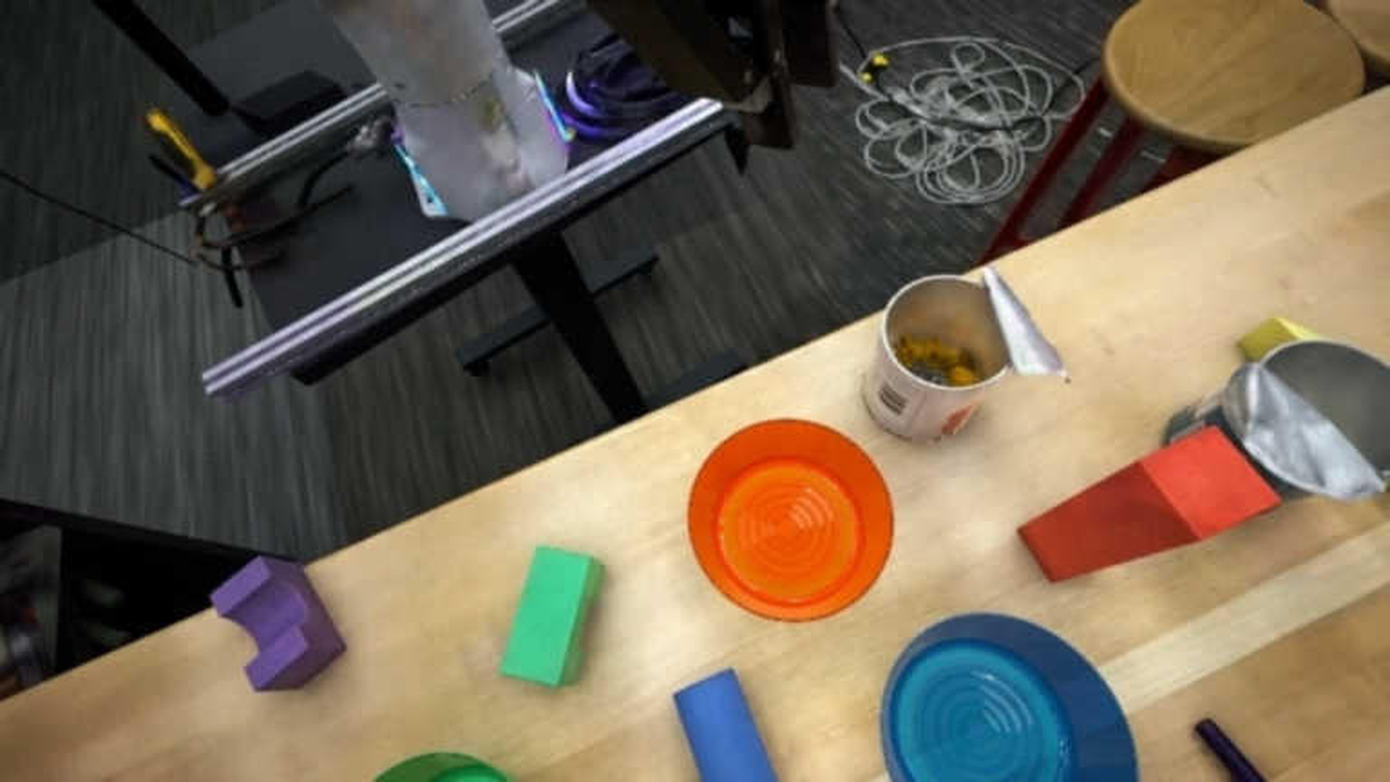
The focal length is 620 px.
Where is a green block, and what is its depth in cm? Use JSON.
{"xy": [545, 592], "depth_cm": 37.2}
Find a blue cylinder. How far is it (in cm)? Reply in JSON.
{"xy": [717, 714], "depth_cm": 33.3}
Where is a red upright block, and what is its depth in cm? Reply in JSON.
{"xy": [1188, 471], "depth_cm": 24.9}
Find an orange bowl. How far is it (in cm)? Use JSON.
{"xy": [786, 529], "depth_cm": 40.1}
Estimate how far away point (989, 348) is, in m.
0.391
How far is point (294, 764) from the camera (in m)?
0.383
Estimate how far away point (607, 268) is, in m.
1.630
